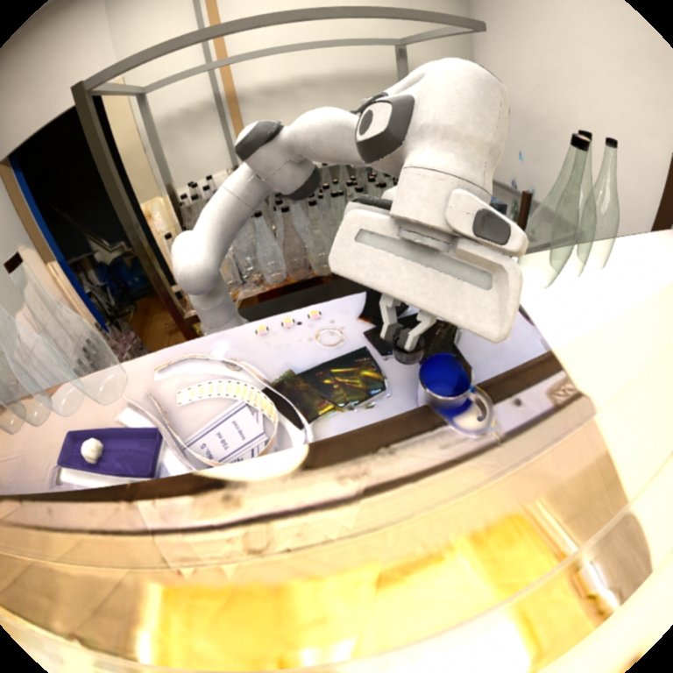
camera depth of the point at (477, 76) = 171 mm
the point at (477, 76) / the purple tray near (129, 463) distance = 594 mm
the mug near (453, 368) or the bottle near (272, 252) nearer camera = the mug
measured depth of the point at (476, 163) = 205 mm
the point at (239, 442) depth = 347 mm
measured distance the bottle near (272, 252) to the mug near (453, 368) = 873 mm
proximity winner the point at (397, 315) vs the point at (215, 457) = the point at (215, 457)
